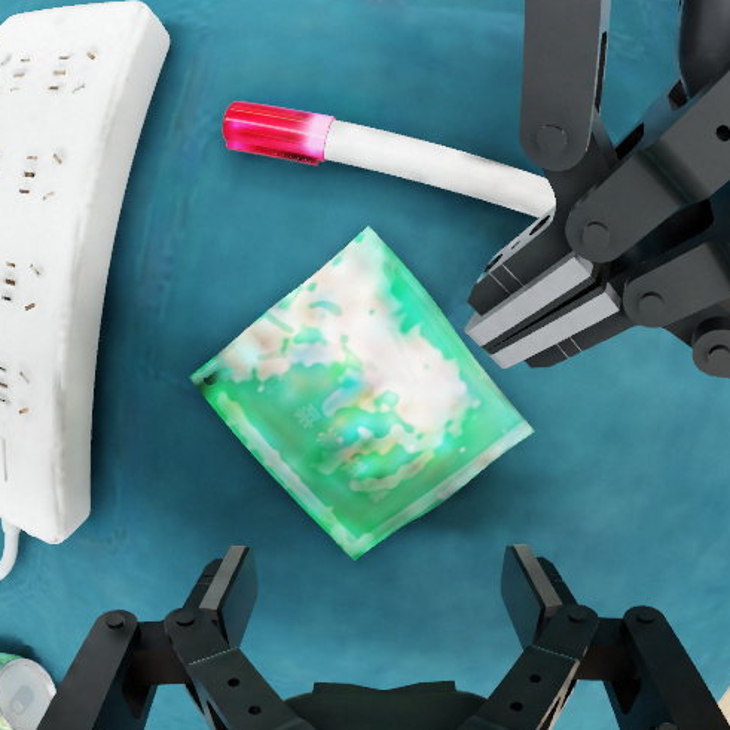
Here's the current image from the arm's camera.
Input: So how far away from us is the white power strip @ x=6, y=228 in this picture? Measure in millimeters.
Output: 134 millimeters.
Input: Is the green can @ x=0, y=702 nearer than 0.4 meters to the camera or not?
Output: Yes.
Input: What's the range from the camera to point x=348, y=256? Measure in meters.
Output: 0.158 meters.
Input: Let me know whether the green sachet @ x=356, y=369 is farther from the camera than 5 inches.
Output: Yes.
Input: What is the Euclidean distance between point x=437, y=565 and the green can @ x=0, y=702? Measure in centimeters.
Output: 27.9 centimeters.
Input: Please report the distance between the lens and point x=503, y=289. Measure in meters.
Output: 0.098 meters.
